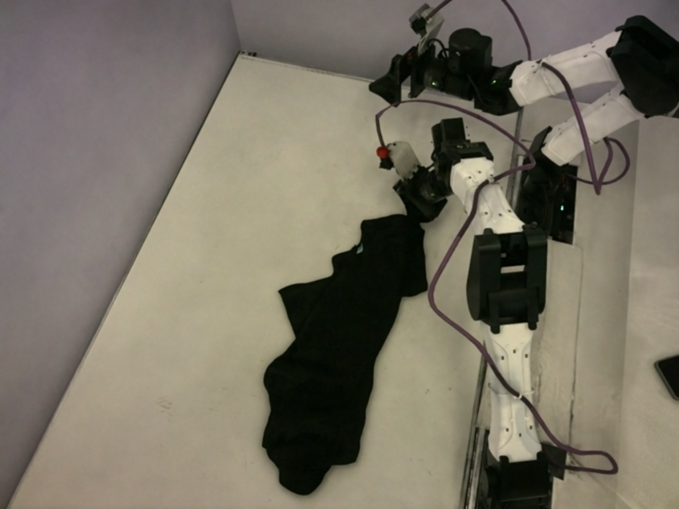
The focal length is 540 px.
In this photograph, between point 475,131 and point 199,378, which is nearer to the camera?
point 199,378

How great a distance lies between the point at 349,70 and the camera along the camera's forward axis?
1403 millimetres

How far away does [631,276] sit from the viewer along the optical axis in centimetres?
106.6

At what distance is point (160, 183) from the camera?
3.840 feet

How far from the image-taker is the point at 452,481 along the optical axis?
2.953 ft

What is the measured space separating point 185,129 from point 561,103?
0.877 meters

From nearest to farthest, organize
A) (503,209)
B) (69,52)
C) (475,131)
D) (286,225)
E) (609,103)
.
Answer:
1. (503,209)
2. (69,52)
3. (609,103)
4. (286,225)
5. (475,131)

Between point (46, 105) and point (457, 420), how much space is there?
82.1 cm

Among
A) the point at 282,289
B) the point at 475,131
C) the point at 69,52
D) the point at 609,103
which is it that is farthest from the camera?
the point at 475,131

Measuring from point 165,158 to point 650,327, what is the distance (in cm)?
102.3

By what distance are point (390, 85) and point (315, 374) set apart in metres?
0.564

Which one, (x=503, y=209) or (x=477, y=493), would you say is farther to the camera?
(x=477, y=493)

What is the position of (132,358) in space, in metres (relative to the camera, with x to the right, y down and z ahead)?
(-0.384, 0.193, 1.011)

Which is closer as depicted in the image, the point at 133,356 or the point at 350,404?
the point at 350,404

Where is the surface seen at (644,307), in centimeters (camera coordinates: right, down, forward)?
(57.9, 10.0, 103.5)

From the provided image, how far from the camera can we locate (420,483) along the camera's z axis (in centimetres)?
89.9

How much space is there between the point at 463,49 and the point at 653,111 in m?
0.310

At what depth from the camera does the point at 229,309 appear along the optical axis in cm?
105.5

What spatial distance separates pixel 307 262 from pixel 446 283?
0.281 metres

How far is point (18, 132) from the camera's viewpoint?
745 mm

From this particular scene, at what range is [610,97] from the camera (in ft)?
2.871

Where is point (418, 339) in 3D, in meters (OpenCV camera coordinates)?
(0.148, 0.159, 1.019)

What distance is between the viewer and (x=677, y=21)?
1.070 m
